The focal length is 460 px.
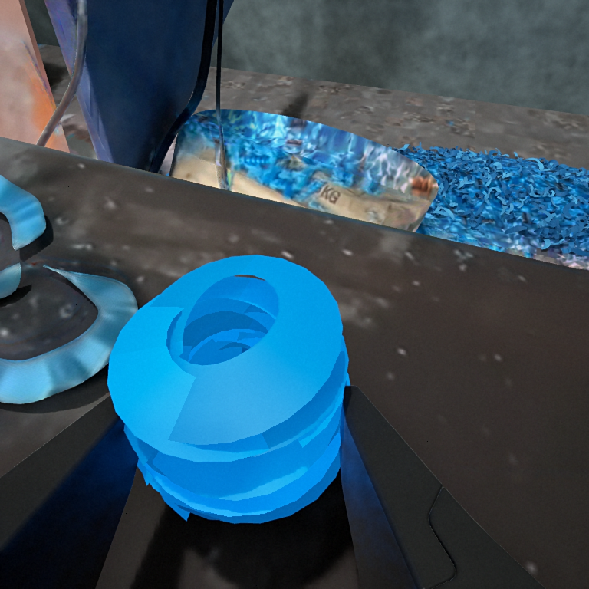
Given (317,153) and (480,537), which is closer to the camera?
(480,537)

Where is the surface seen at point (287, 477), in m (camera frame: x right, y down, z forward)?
(-0.001, 0.034, 0.085)

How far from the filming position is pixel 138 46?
667 millimetres

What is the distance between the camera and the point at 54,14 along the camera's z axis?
1.765 ft

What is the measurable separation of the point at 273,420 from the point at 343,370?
20 millimetres

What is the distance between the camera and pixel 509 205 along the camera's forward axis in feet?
3.222

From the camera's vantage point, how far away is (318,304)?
87mm

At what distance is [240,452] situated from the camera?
78 mm

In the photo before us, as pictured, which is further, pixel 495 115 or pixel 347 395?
pixel 495 115

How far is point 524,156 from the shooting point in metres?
1.136

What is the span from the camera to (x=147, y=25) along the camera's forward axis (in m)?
0.667

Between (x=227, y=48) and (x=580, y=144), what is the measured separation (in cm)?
102.5

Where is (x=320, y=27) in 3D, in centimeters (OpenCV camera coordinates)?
(7.4, -74.5, 127.8)

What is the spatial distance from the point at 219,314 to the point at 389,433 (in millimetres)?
43

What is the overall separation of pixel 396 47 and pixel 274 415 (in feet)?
4.633

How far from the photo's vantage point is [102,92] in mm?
632

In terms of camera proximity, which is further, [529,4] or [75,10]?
[529,4]

